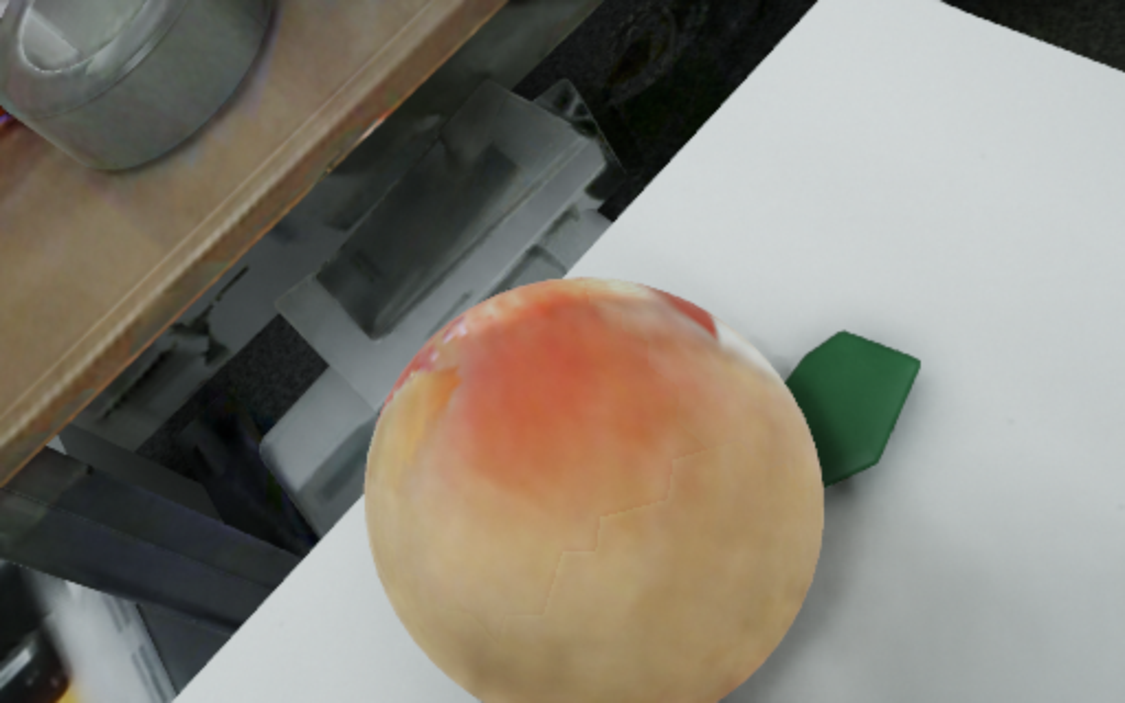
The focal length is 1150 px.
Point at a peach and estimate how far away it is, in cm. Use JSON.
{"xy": [598, 512], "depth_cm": 15.1}
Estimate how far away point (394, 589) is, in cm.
17.0
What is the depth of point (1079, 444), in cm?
19.3
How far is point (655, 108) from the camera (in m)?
1.220
